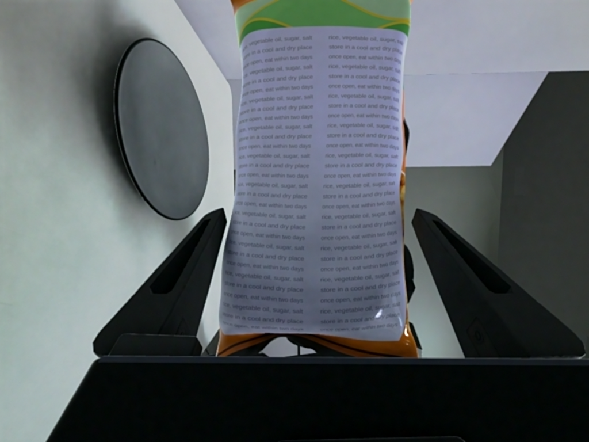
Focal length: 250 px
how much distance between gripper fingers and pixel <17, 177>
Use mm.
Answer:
211
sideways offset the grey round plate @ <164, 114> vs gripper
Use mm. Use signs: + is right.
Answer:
-197
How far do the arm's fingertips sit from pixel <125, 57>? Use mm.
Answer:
267
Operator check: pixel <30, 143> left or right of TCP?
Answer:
left
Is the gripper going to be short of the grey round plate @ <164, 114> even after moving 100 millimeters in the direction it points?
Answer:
yes
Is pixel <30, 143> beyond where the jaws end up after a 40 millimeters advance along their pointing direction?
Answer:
yes
